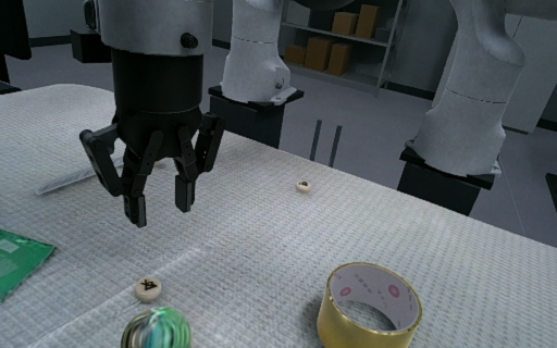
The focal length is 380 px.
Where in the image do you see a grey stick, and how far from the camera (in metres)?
[51, 184], 0.496 metres

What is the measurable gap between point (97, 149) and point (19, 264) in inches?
6.87

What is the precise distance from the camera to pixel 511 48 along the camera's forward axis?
618 mm

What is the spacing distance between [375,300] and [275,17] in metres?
0.674

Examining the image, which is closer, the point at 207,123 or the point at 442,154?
the point at 207,123

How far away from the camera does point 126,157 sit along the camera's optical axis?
352mm

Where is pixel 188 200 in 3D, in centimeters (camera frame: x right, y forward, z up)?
(-9.5, 39.9, -2.8)

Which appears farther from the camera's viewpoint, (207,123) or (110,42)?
(207,123)

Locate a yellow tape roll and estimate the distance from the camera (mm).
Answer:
(331,321), 332 mm

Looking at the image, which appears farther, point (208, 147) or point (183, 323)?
point (208, 147)

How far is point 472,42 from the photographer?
635mm

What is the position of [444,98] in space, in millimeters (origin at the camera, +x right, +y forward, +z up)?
(310, 703, 141)

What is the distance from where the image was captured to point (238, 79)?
2.932ft

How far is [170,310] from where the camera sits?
0.285m

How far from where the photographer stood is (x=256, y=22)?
83.3 cm

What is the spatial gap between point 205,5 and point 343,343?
0.984 feet

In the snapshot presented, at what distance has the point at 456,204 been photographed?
0.719 meters

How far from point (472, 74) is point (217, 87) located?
0.587 metres

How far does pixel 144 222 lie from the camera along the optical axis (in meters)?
0.370
